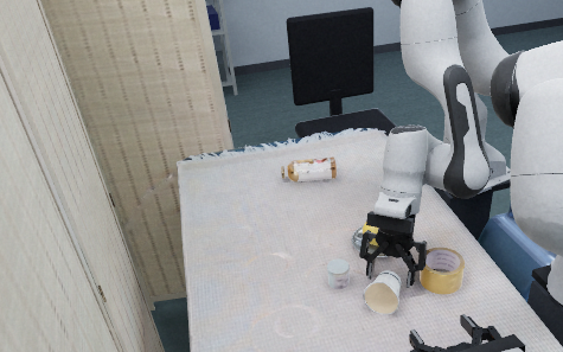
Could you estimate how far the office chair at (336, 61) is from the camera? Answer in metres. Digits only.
2.52

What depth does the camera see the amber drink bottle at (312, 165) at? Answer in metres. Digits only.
1.49

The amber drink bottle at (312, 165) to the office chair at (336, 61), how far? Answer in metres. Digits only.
1.17

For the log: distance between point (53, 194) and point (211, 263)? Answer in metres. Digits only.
0.55

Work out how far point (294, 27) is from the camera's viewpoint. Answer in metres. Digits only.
2.39

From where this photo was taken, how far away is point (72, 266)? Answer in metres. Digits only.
0.75

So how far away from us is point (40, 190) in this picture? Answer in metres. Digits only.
0.69

